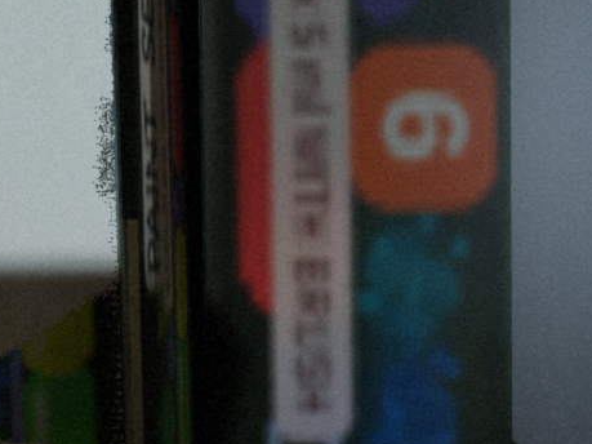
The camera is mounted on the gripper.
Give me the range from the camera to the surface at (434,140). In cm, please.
The distance between the lens and the surface at (434,140) is 9.0 centimetres.

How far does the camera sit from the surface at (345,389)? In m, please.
In this image, the depth of the surface at (345,389) is roughly 0.092 metres.

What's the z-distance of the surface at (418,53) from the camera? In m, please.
The estimated depth of the surface at (418,53) from the camera is 0.090 metres.

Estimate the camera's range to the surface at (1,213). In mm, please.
The surface at (1,213) sits 125 millimetres from the camera.

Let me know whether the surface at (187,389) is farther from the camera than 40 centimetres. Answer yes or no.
no

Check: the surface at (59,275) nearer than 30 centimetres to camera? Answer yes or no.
yes

